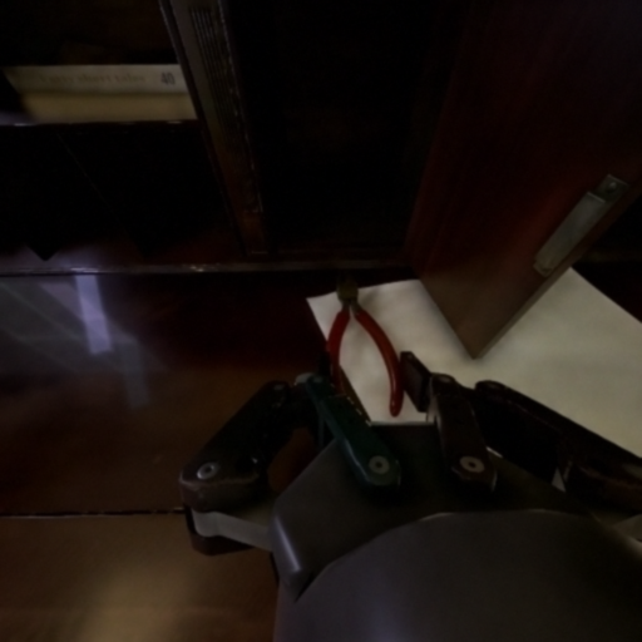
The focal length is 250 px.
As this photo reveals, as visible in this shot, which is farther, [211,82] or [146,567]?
[211,82]

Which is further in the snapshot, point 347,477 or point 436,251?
point 436,251

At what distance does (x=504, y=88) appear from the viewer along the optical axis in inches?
5.48

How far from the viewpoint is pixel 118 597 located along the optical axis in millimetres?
129

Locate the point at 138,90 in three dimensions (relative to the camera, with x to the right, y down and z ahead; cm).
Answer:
(-18.9, -23.8, 25.7)

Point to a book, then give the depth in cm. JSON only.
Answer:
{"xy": [64, 65], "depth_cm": 24.8}

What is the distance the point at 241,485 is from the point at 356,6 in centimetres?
49.7

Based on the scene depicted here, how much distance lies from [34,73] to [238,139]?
254mm

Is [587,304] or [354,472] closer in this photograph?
[354,472]

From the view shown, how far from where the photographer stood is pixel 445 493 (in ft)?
0.22

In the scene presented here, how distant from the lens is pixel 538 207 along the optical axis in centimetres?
13.2

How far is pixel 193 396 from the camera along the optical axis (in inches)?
7.66

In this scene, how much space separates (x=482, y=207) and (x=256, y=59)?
0.747 ft

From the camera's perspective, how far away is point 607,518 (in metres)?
0.07

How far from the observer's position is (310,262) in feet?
0.94

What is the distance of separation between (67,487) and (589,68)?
13.77 inches

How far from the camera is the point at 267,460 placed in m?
0.10

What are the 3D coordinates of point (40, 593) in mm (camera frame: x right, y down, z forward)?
(-147, 143, 131)
